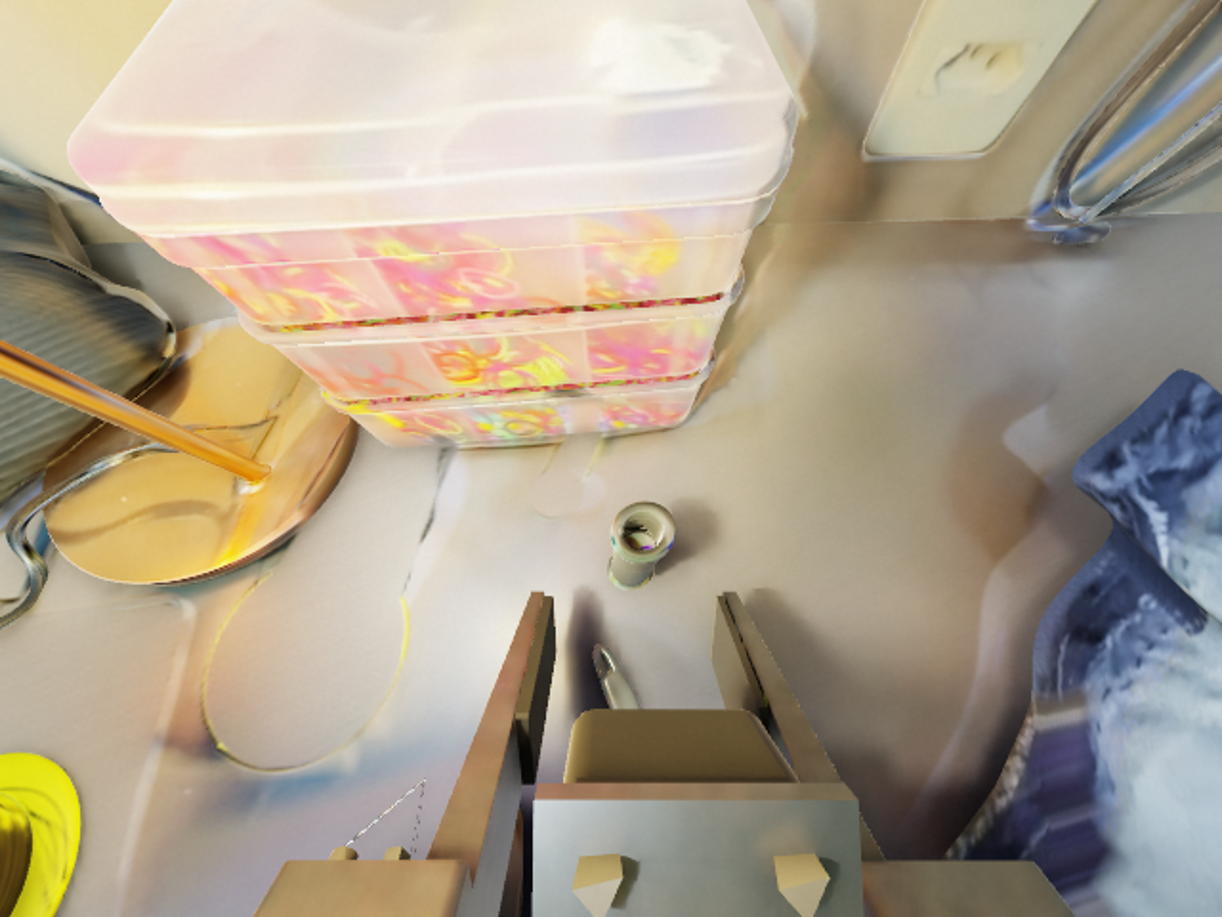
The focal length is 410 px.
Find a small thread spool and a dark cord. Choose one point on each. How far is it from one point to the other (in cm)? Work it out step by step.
Small thread spool: pixel (636, 547), depth: about 14.6 cm
Dark cord: pixel (12, 532), depth: about 16.0 cm
Difference in the image plane: about 24.6 cm
Depth difference = 16.0 - 14.6 = 1.4 cm
Total distance = sqrt(difference in the image plane^2 + depth difference^2) = sqrt(24.6^2 + 1.4^2) = 24.6 cm
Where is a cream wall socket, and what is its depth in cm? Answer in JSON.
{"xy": [980, 73], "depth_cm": 18.8}
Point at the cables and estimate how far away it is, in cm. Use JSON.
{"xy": [1158, 60], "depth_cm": 18.1}
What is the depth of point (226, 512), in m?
0.172
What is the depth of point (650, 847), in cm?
3.3
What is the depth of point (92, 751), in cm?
14.7
